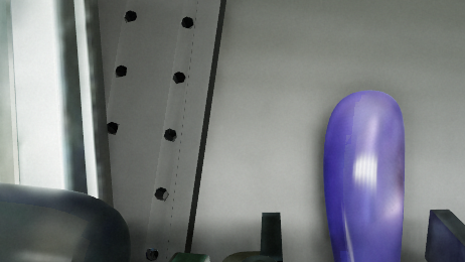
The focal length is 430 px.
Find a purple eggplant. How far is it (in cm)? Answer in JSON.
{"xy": [369, 162], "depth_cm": 16.6}
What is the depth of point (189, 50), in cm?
18.8
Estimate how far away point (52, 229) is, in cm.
10.1
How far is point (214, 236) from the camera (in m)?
0.191
